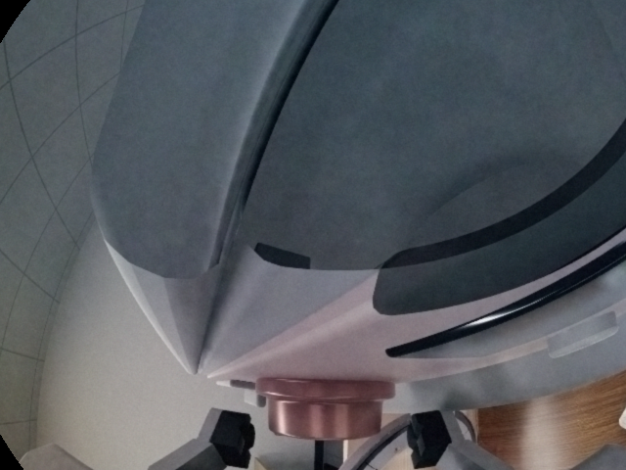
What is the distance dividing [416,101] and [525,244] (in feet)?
0.501

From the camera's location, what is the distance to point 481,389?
0.067 metres

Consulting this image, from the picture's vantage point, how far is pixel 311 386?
0.063m

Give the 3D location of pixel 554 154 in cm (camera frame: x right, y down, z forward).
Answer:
(19.0, -6.6, 14.1)

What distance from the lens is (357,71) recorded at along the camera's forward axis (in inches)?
4.93

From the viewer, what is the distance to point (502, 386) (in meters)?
0.060

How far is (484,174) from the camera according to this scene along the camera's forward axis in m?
0.173

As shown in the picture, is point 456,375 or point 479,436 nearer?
point 456,375

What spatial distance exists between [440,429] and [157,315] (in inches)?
3.57

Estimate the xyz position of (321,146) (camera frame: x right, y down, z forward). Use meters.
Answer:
(0.005, -0.059, 0.171)

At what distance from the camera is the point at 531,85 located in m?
0.106

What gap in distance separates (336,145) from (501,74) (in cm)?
11.7

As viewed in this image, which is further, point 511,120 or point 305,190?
point 305,190

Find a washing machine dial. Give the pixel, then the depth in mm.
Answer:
(329,414), 62 mm

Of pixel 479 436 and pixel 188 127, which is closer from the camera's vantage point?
pixel 188 127

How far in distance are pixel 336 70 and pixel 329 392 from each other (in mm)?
147

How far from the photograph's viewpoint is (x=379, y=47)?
0.112 m

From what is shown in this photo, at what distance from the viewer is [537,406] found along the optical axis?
24.5 centimetres
